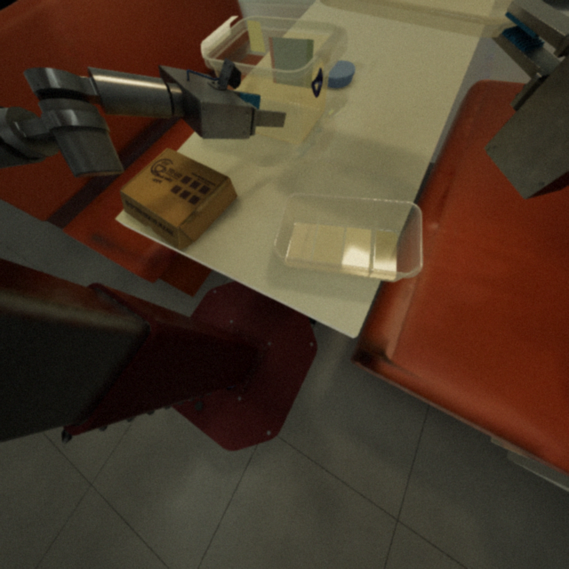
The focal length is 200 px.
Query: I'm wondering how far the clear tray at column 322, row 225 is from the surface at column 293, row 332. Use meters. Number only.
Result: 0.461
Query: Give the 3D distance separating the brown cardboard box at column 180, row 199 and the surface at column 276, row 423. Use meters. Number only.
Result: 0.697
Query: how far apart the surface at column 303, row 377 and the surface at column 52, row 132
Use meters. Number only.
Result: 0.759
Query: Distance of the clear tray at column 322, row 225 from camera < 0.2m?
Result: Nope.
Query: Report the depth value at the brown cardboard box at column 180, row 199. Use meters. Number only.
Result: 0.401
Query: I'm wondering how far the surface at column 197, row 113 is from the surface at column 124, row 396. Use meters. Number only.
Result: 0.384
